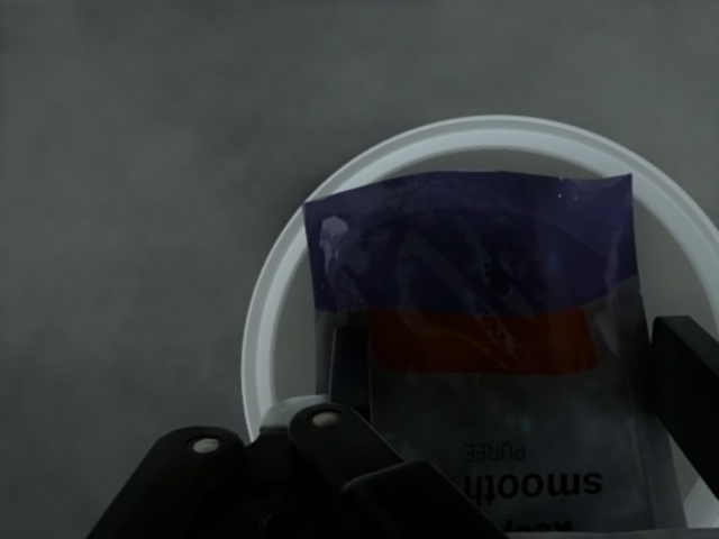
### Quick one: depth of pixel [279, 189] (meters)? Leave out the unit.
0.185

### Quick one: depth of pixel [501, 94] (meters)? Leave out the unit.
0.183

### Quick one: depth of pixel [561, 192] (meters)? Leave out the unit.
0.155

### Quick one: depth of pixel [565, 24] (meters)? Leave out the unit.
0.184

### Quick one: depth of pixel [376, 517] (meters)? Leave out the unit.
0.089

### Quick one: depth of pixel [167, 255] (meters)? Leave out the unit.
0.186

